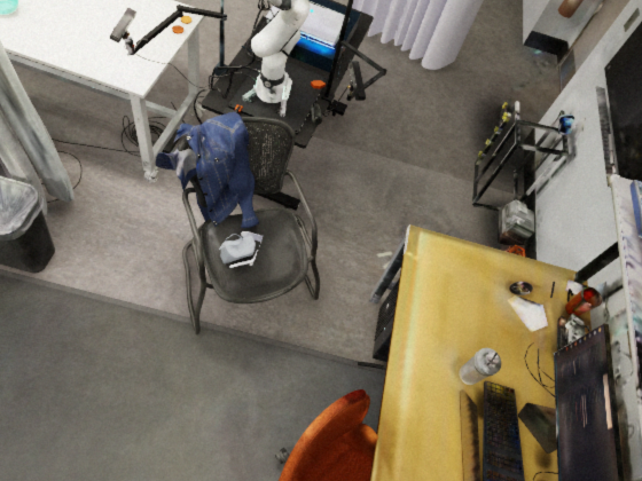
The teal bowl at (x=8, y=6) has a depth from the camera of 268 cm.
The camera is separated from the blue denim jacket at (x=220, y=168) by 227 cm.
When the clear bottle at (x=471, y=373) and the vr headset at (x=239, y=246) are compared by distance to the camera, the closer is the clear bottle.
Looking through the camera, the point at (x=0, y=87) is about 219 cm away.
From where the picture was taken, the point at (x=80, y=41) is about 264 cm away.
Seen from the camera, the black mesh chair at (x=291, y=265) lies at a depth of 254 cm.
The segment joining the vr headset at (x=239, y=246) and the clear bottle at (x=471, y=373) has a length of 117 cm.
